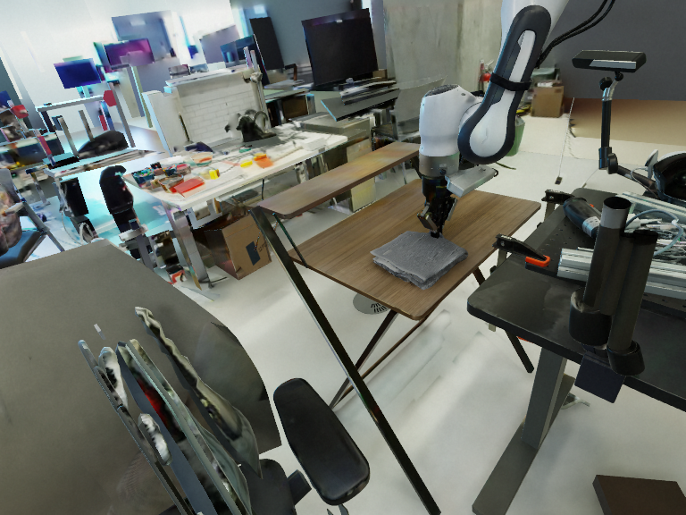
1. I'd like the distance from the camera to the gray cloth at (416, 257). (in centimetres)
88.7
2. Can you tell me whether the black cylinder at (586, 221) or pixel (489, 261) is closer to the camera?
black cylinder at (586, 221)
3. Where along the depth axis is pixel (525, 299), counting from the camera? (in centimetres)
65.1
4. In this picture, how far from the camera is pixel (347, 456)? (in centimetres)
58.9
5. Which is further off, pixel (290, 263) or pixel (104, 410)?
pixel (290, 263)
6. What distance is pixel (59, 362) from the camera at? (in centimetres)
62.3
